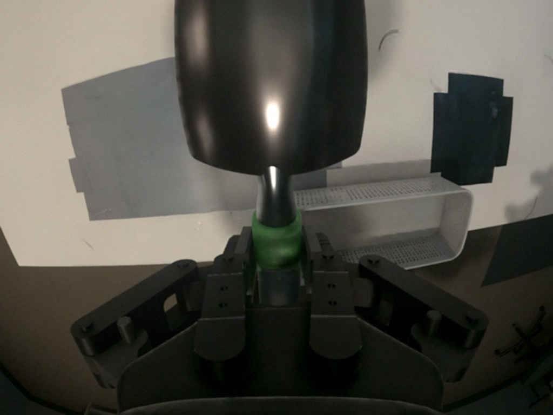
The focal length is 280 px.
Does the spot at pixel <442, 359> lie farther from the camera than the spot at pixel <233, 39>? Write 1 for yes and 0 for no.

0

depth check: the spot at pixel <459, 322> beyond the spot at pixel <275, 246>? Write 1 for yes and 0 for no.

0

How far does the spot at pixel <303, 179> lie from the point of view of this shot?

~33.0 centimetres

